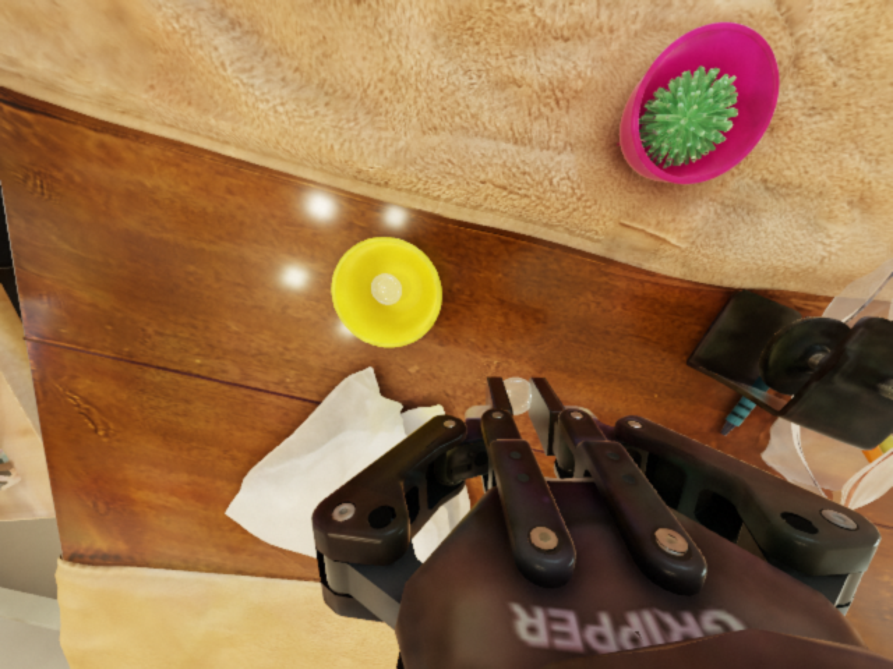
Tell me how to nudge the arm so it's aiming right at the yellow container at pixel [367, 317].
A: right 8.5 cm and up 3.2 cm
B: left 8.5 cm and up 3.2 cm
C: left 8.5 cm and down 3.2 cm
D: right 8.5 cm and down 3.2 cm
B

from the fingertips, is the green ball under 40 cm away
A: Yes
B: No
A

Could you work out how far sideways the hand must move to line up with the black clamp at pixel [745, 347]?
A: right 15.6 cm
B: left 15.6 cm
A

what's the forward distance to the black clamp at pixel [745, 347] from the fingertips along the gripper's pointing direction
A: 2.6 cm
B: 1.4 cm
C: 4.8 cm
D: 8.7 cm
C

If the gripper moves 3 cm in the direction it points, is it still short of the yellow container at pixel [367, 317], or not?
A: No
B: Yes
B

